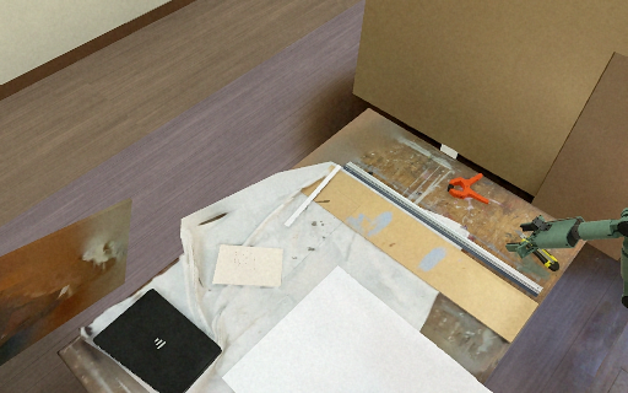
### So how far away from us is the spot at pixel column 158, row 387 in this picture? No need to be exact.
1.4 m or so.

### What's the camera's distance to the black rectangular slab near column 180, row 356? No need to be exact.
It's roughly 1.5 m from the lens.

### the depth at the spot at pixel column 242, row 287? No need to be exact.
Close to 1.7 m.

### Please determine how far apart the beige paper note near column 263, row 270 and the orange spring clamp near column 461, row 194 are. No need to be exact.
0.8 m

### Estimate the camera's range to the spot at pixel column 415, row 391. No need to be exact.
That's 1.5 m.

